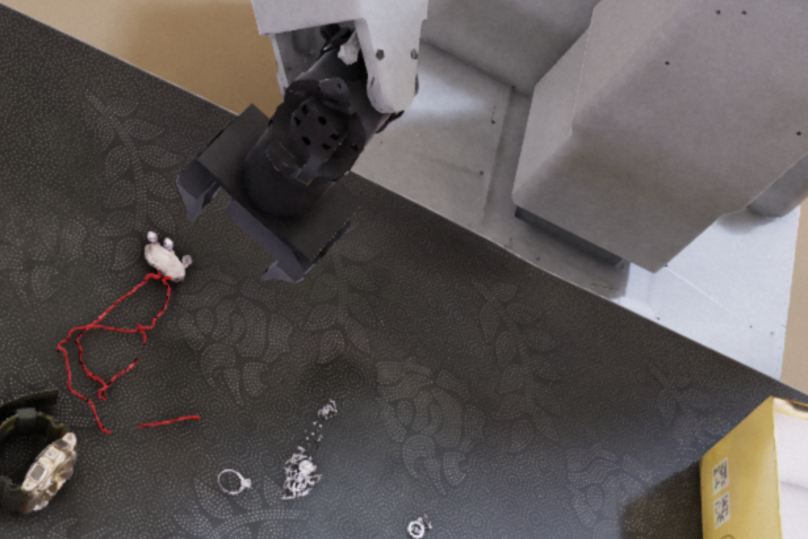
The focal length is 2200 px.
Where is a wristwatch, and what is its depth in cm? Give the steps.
Location: (46, 466)
Edge pixels: (5, 401), (43, 507)
Span in the image = √((43 - 5)² + (507 - 401)²) = 113 px
Actual span ≈ 7.7 cm
Depth = focal length × actual span / span in the image = 2200 × 7.7 / 113 = 149.9 cm
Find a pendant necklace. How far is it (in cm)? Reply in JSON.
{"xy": [155, 253], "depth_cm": 160.6}
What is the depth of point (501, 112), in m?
2.137
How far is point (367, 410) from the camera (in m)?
1.644
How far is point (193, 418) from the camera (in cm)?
155.5
